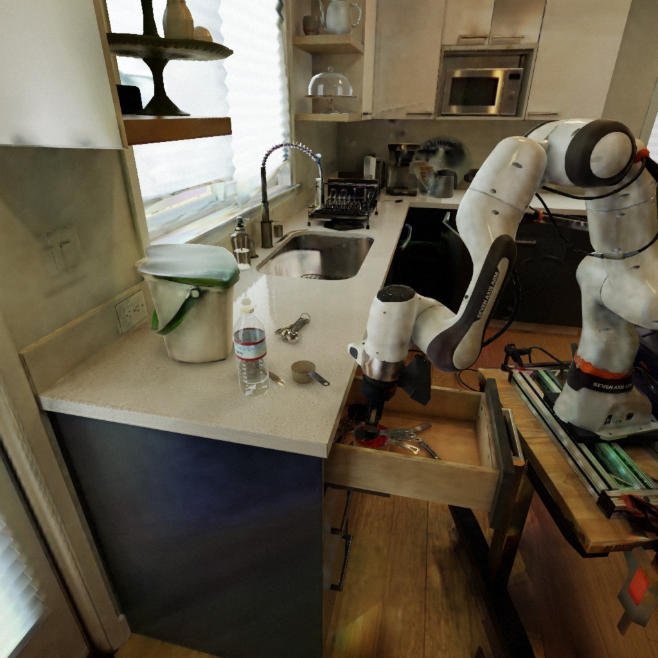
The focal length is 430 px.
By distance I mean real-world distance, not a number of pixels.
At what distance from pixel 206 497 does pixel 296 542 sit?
22.5 cm

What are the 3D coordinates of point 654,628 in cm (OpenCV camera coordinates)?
(103.1, 94.9, 135.4)

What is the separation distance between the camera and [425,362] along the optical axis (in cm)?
91.4

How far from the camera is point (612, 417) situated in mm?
964

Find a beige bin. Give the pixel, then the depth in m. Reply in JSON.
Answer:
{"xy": [204, 297], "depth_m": 0.927}

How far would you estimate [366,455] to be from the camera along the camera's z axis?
859 millimetres

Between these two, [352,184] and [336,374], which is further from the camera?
[352,184]

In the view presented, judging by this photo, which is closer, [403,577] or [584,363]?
[584,363]

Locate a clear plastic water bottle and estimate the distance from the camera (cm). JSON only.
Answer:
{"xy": [254, 347], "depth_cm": 83.5}

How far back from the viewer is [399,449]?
0.980m

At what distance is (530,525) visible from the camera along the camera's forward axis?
1689mm

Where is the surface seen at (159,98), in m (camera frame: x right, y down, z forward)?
(-0.351, -0.477, 0.885)

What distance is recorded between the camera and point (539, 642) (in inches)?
51.80

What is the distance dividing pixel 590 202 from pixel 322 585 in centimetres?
101.0

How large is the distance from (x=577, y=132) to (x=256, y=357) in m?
0.677

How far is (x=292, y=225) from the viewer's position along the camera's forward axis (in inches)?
89.74

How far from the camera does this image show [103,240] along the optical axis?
41.85 inches

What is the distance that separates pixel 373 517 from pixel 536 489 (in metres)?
0.863

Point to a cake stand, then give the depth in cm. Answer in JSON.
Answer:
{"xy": [162, 50], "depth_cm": 79.6}

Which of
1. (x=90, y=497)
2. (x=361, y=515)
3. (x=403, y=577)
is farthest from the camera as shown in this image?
(x=361, y=515)
